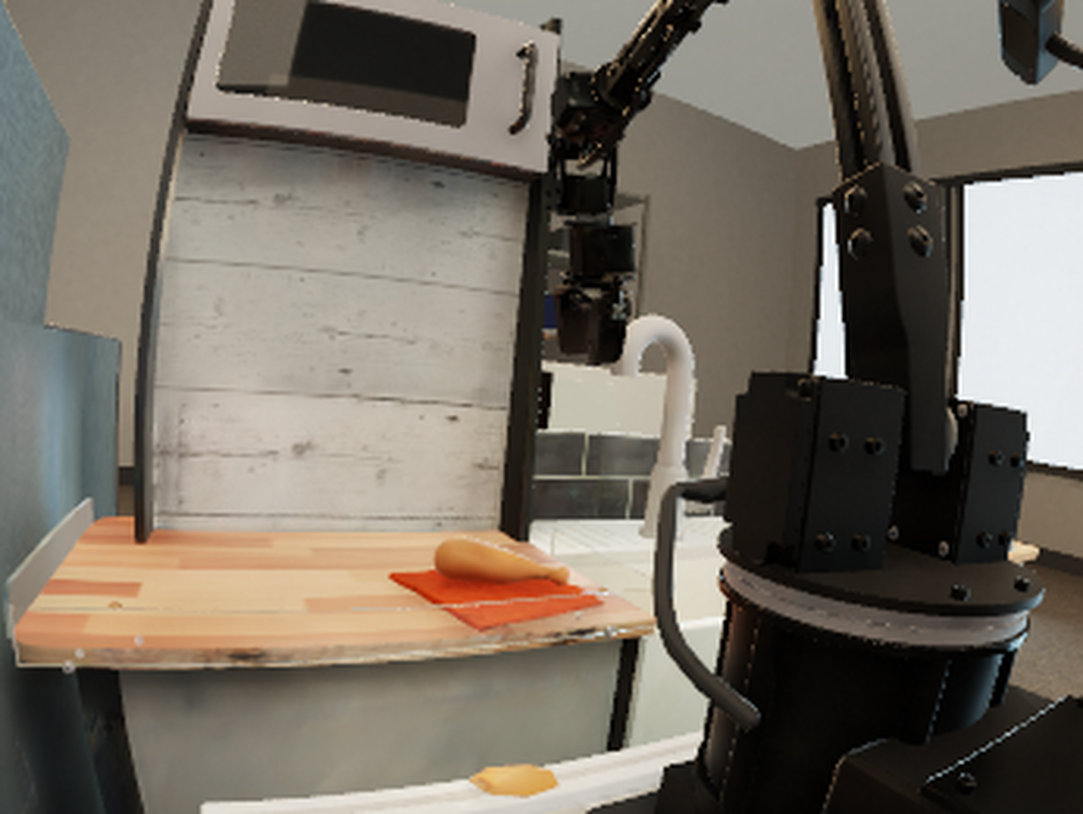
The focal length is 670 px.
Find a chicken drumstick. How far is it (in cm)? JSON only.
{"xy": [461, 565], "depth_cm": 42.8}
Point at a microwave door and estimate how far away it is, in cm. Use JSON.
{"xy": [342, 57], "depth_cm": 47.7}
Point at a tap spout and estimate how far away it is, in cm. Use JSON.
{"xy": [677, 352], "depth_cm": 64.8}
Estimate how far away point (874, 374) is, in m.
0.17
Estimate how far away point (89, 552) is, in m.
0.42
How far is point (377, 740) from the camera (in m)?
0.37
